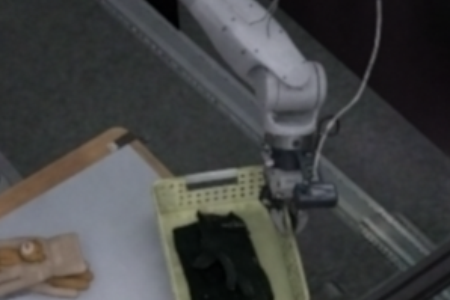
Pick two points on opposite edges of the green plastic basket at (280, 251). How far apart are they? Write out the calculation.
Actual size ≈ 21.1 cm
Edge pixels: (167, 268), (294, 239)
Size in the image = √((294 - 167)² + (268 - 239)²) = 130 px
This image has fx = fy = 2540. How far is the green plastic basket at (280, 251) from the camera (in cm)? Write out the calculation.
Distance from the camera = focal length · actual size / size in the image = 2540 · 21.1 / 130 = 412.3 cm
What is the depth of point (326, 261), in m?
4.916
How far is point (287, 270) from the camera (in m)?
4.065
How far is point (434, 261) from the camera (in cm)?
253.5
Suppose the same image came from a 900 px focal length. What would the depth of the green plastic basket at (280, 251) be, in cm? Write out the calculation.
Distance from the camera = focal length · actual size / size in the image = 900 · 21.1 / 130 = 146.1 cm
